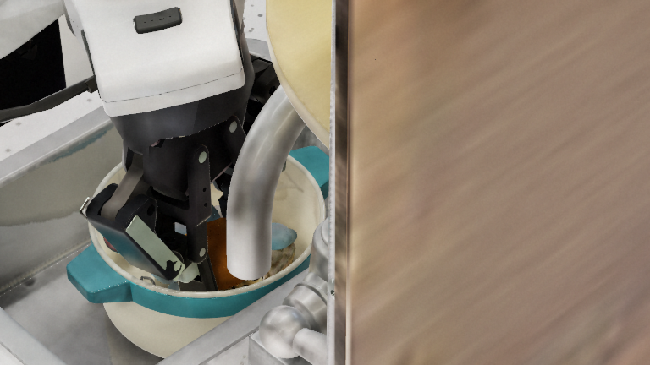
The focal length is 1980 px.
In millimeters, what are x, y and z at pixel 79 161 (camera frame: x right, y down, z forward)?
(-134, -11, 1078)

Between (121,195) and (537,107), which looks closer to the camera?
(537,107)

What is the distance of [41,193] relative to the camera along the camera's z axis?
1.07 metres

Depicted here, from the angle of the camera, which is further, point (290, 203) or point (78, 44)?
point (78, 44)

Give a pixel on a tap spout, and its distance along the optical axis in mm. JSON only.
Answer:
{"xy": [250, 226], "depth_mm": 806}

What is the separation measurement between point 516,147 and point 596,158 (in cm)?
5.6

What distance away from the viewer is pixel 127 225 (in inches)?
36.98

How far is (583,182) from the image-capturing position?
72.4 cm

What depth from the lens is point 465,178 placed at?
0.66 meters

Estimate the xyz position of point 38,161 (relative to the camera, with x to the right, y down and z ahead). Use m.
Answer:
(-0.153, -0.011, 1.058)

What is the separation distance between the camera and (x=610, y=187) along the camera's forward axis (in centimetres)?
74.1

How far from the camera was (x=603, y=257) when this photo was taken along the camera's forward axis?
766 mm

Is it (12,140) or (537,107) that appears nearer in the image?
(537,107)

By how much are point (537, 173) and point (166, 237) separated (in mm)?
340

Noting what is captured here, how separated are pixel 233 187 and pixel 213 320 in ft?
0.71

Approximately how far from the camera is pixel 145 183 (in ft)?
3.14

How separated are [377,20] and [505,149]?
10.8 centimetres

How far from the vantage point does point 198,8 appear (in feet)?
2.85
